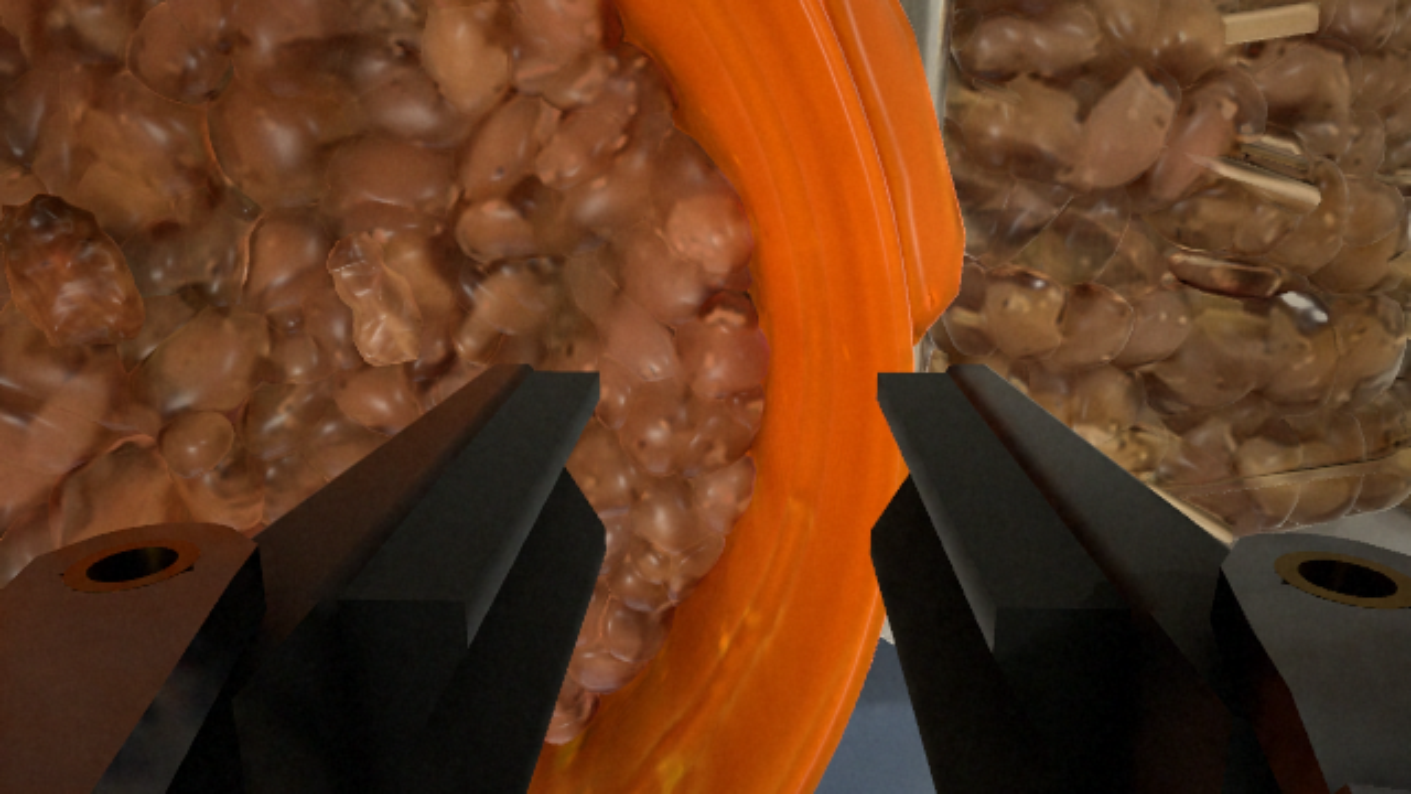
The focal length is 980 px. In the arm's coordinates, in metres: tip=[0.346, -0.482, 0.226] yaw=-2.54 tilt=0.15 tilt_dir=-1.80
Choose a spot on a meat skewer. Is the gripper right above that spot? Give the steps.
Meat skewer: pixel (1105, 31)
Going straight down, the gripper lands at: (678, 329)
Gap right in the image ≈ 0.120 m
Gap up in the image ≈ 0.080 m
Image right, in the arm's axes = (cos(yaw), sin(yaw)) = (cos(-2.54), sin(-2.54)) = (-0.824, -0.566)
Image up, in the arm's axes = (-sin(yaw), cos(yaw)) = (0.566, -0.824)
Move = gap right · image right + gap up · image up = 0.120 · (-0.824, -0.566) + 0.080 · (0.566, -0.824) = (-0.054, -0.134) m
Goal = tip + move = (0.346, -0.482) + (-0.054, -0.134) = (0.292, -0.616) m
Distance to move = √((-0.054)² + (-0.134)²) = 0.144 m
Lined up (within 0.02 m)? 0.144 ≥ 0.02, so no
